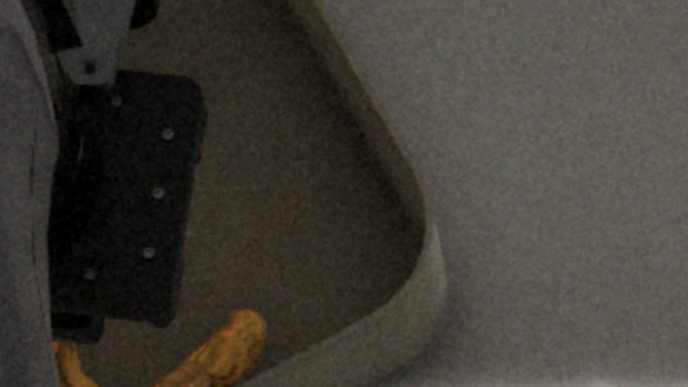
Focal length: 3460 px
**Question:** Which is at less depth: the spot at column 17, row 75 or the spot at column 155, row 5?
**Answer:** The spot at column 17, row 75

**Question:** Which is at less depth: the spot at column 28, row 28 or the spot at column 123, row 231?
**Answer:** The spot at column 28, row 28

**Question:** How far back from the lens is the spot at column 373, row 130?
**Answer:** Approximately 100.7 centimetres

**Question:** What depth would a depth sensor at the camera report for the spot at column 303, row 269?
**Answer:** Approximately 103.4 centimetres

